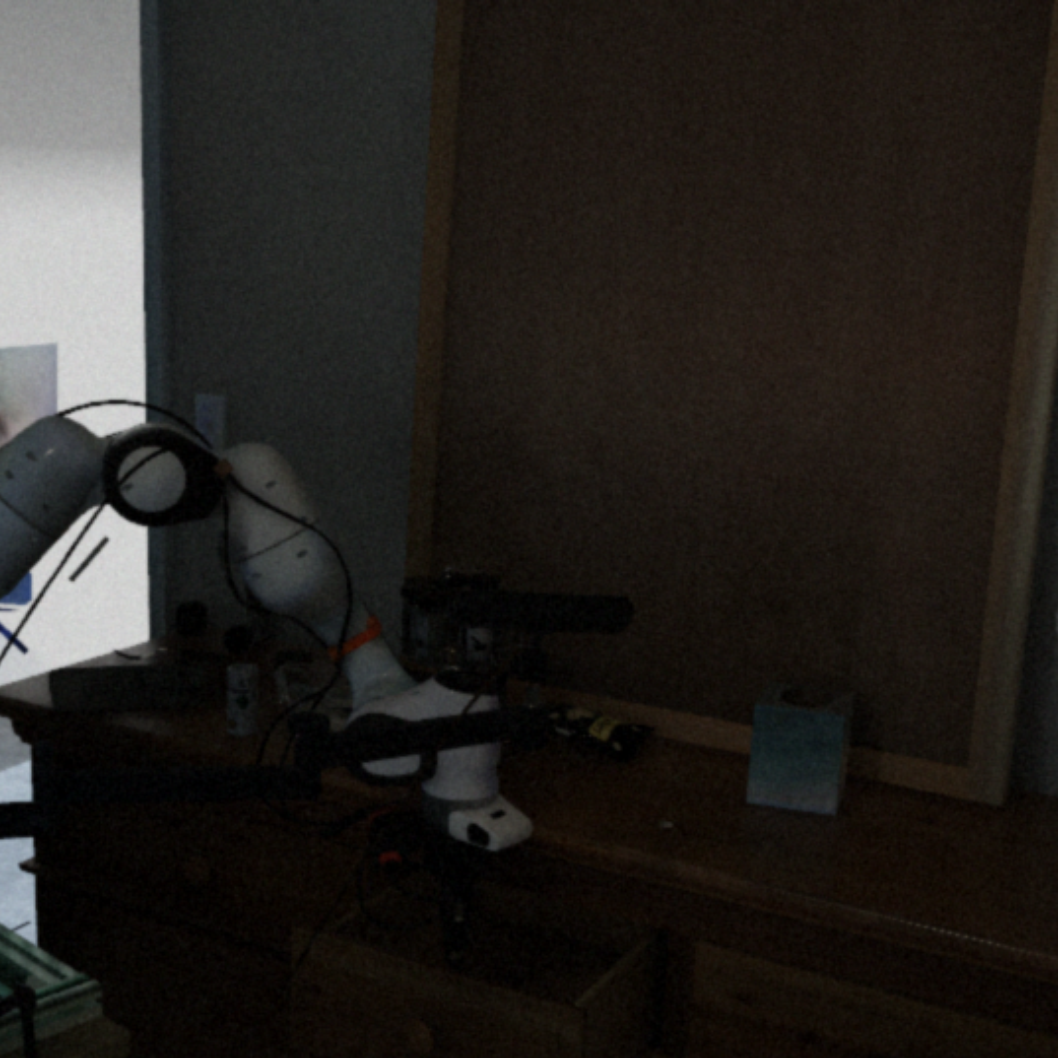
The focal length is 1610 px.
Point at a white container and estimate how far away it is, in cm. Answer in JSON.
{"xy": [247, 690], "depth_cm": 218.1}
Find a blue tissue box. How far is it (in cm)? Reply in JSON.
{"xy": [791, 743], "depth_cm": 199.2}
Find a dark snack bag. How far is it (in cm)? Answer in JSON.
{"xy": [615, 741], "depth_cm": 217.3}
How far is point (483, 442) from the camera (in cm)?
235.3
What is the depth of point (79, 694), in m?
2.309
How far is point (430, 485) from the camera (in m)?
2.404
